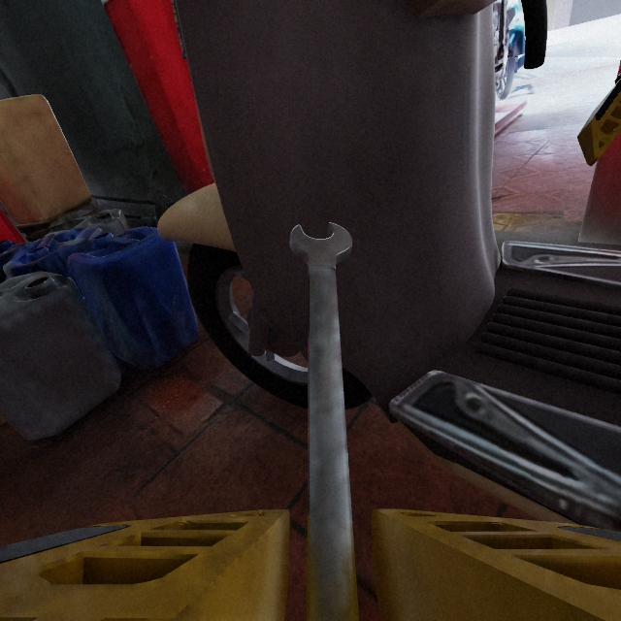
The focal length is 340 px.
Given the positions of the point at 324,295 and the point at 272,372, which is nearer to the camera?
the point at 324,295

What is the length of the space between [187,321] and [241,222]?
909 mm

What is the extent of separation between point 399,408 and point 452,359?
0.331 ft

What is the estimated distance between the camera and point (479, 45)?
1.242ft

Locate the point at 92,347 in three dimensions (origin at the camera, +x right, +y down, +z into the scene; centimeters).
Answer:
(-56.7, 9.7, 87.4)

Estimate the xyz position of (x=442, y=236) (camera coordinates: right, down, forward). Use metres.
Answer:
(0.142, -0.079, 0.359)

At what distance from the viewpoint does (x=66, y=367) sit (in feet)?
2.749

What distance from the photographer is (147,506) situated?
2.228 feet

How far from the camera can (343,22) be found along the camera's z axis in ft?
0.716

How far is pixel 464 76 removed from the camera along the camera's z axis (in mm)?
327

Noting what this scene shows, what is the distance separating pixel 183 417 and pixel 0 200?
121.2cm

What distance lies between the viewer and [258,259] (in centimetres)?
23.1

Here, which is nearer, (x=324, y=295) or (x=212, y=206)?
(x=324, y=295)

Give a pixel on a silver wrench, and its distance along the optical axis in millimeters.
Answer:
[331,517], 66 millimeters

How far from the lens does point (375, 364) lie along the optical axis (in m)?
0.333

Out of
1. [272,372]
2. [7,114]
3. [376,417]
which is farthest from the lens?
[7,114]

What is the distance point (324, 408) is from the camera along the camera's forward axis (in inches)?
3.29

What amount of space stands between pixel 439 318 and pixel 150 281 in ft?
2.578
